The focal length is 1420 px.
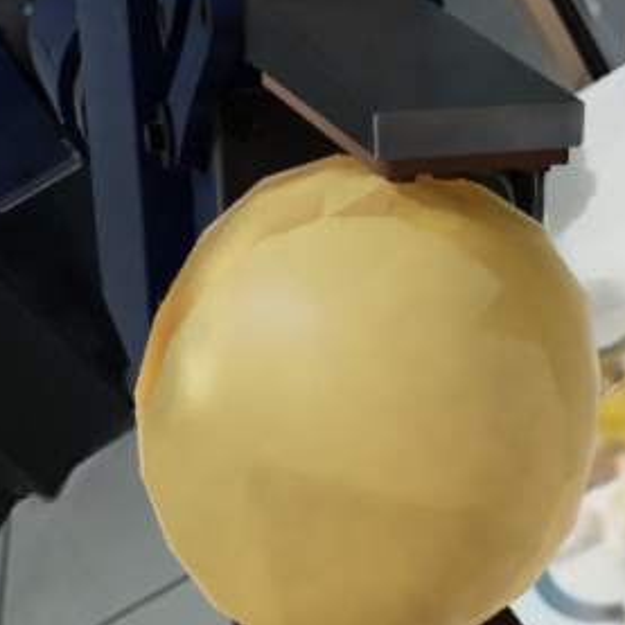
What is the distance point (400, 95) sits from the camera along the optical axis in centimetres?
14.1

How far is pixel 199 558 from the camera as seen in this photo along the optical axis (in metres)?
0.149

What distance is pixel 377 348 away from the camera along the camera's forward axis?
0.132m

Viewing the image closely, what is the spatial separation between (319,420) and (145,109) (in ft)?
0.381

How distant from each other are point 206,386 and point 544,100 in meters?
0.043

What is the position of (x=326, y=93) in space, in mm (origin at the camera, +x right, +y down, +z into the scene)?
(2, -23, 152)

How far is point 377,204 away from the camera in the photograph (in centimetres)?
14.0

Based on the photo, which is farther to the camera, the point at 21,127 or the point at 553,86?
the point at 21,127

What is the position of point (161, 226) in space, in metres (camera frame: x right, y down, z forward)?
(-0.025, -0.014, 0.246)

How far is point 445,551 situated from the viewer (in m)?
0.138

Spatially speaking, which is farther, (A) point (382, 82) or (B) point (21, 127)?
(B) point (21, 127)

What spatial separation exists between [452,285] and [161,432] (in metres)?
0.033

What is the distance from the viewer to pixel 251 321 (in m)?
0.137

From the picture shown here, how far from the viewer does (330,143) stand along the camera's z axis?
220 mm

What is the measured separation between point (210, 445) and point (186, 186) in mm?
110

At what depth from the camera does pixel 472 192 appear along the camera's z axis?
0.148 m
